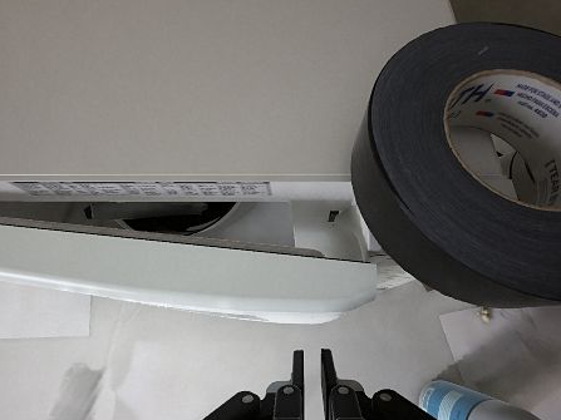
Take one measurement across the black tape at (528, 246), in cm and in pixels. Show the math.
True size ≈ 15.4 cm
Opposite edges: (485, 21), (485, 307)
Size in the image = 307 − 21 = 286 px
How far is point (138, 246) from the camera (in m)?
0.177
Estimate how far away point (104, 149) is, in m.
0.202
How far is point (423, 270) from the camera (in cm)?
14.8
